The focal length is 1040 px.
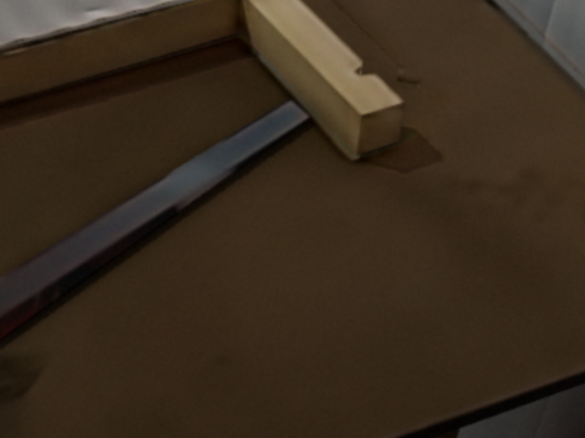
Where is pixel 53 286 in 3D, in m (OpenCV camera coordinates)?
(-0.207, 0.058, 0.898)

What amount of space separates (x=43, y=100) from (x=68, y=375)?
0.362m

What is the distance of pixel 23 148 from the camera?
1.032m

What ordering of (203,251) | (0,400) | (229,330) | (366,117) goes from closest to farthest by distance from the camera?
(0,400)
(229,330)
(203,251)
(366,117)

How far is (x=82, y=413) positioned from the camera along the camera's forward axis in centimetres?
81.4

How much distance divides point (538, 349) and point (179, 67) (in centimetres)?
50.6

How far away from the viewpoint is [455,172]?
1039mm

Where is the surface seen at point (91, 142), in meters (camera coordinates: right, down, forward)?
(-0.202, -0.077, 1.044)

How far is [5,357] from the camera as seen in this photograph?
33.46 inches

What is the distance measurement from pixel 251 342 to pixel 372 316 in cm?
10.9

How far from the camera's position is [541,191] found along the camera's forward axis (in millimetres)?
1028

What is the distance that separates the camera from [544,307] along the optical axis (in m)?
0.918

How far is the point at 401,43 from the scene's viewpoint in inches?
46.95

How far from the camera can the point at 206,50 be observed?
116.4 cm

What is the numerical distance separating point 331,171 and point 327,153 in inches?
1.08

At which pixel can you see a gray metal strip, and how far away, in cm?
[206, 169], 101.1 cm

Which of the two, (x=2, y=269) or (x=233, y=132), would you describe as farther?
(x=233, y=132)

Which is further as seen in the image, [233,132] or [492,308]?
[233,132]
